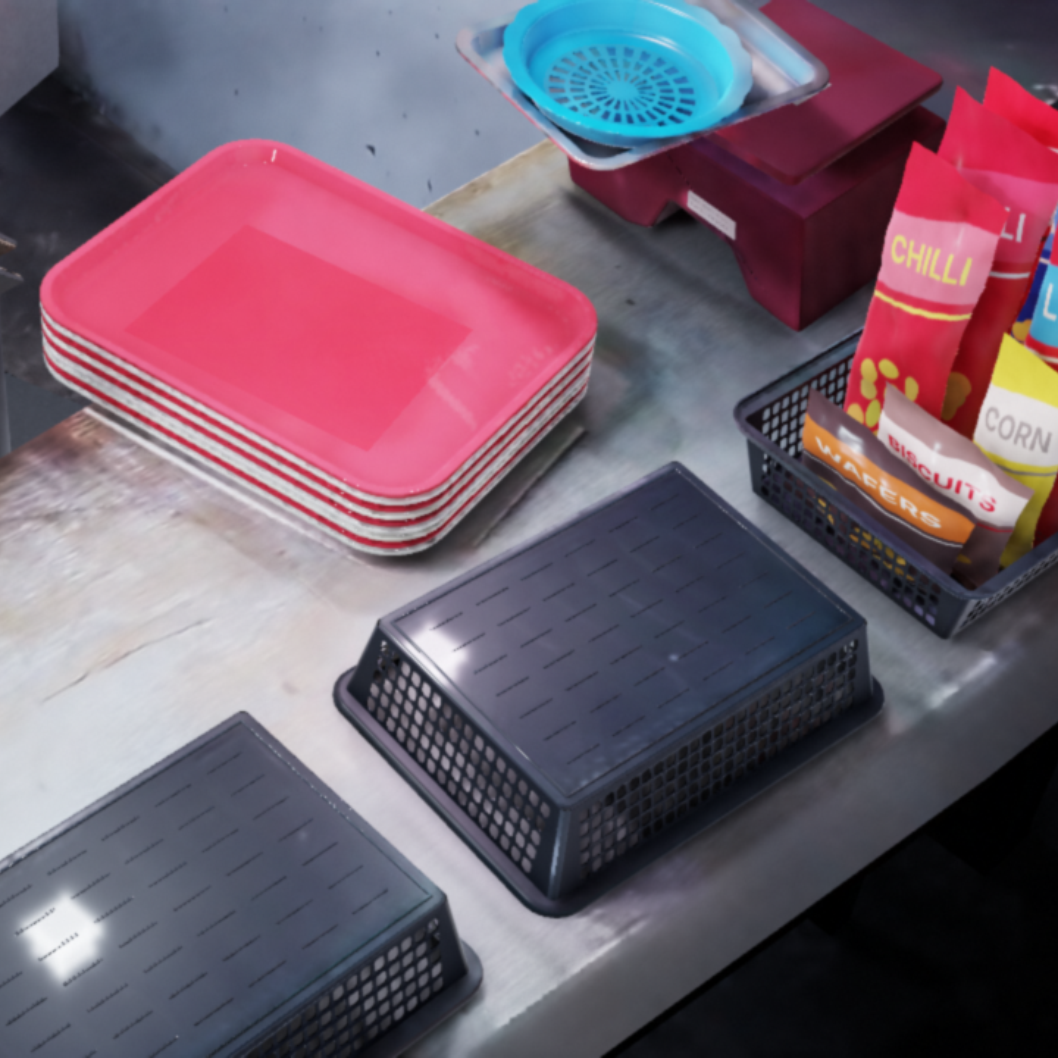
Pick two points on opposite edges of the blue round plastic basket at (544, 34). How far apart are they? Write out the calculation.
Physical span ≈ 22.1 cm
Opposite edges: (509, 74), (750, 74)
Apparent span = 750 - 509 = 241 px
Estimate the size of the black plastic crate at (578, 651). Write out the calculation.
Physical span ≈ 37.5 cm
Opposite edges: (424, 801), (794, 558)
Apparent span = sqrt((794 - 424)^2 + (801 - 558)^2) = 443 px
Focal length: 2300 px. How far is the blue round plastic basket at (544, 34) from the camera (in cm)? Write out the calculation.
Distance from the camera = focal length * physical span / apparent span = 2300 * 22.1 / 241 = 210.9 cm
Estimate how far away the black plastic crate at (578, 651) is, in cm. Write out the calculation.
Distance from the camera = focal length * physical span / apparent span = 2300 * 37.5 / 443 = 194.7 cm
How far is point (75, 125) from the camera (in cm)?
372.6
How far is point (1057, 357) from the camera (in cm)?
195.2
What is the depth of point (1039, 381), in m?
1.95
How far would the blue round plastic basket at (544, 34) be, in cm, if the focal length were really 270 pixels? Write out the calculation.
Distance from the camera = focal length * physical span / apparent span = 270 * 22.1 / 241 = 24.8 cm
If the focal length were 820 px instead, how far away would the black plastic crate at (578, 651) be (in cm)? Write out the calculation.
Distance from the camera = focal length * physical span / apparent span = 820 * 37.5 / 443 = 69.4 cm
